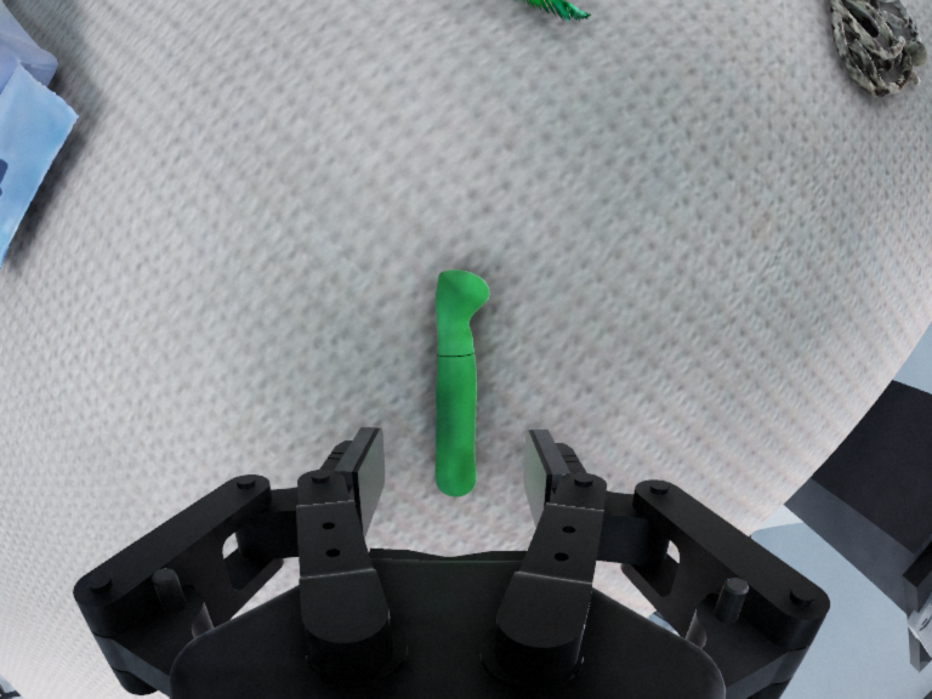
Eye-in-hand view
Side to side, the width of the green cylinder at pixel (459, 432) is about 1.4 cm.
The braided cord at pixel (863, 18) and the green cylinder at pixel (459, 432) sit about 27.0 cm from each other.
